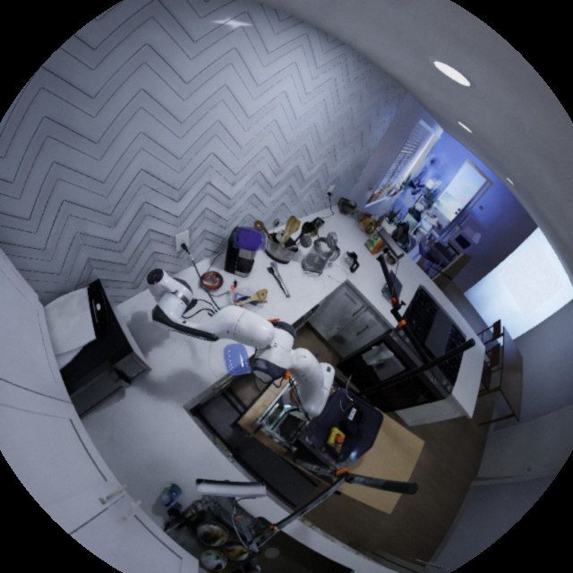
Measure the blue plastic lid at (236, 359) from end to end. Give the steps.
Physical size ≈ 16.3 cm
Edge pixels: (232, 343), (240, 375)
Size in pixels = sqrt((240 - 232)^2 + (375 - 343)^2) = 33 px
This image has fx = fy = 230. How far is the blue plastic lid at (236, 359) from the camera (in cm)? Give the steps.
Distance = focal length * physical size / size in pixels = 230 * 16.3 / 33 = 113.6 cm
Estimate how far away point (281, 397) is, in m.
1.165
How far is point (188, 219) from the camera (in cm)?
98.4
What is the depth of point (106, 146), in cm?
44.2
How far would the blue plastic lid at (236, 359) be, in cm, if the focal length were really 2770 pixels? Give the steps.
Distance = focal length * physical size / size in pixels = 2770 * 16.3 / 33 = 1368.2 cm
